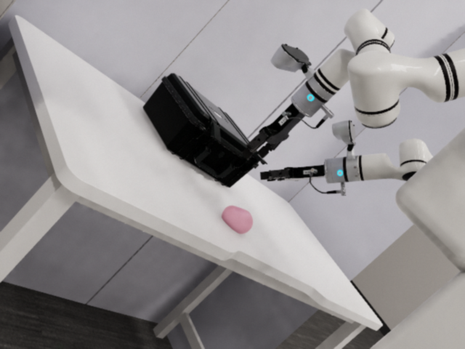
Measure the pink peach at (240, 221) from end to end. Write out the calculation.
Actual size ≈ 7.3 cm
Endpoints: (226, 206), (249, 230)
Size in the image = √((249 - 226)² + (230 - 206)²) = 33 px
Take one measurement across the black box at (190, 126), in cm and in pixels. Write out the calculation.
Actual size ≈ 31.8 cm
Endpoints: (151, 95), (248, 172)
Size in the image = √((248 - 151)² + (172 - 95)²) = 124 px
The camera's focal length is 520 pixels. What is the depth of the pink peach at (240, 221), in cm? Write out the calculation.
Distance from the camera = focal length · actual size / size in the image = 520 · 7.3 / 33 = 115.0 cm
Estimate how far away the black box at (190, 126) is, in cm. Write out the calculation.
Distance from the camera = focal length · actual size / size in the image = 520 · 31.8 / 124 = 133.4 cm
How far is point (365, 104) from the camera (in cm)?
77.5
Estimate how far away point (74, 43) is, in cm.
126.2
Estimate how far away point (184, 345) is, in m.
2.05
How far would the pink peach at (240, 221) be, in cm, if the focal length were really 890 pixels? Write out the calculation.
Distance from the camera = focal length · actual size / size in the image = 890 · 7.3 / 33 = 196.9 cm
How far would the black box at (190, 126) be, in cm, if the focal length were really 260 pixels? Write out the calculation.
Distance from the camera = focal length · actual size / size in the image = 260 · 31.8 / 124 = 66.7 cm
